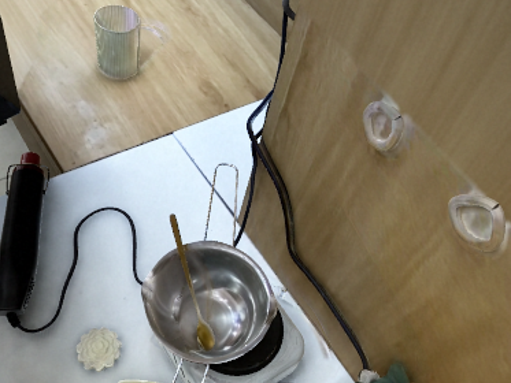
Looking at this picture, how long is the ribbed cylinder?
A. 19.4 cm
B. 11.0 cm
B.
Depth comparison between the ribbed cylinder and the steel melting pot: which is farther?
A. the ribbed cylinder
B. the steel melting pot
A.
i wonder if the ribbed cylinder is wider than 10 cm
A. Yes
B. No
B.
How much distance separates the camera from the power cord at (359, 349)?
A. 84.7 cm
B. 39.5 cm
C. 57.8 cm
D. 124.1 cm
C.
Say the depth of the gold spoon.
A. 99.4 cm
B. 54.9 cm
B.
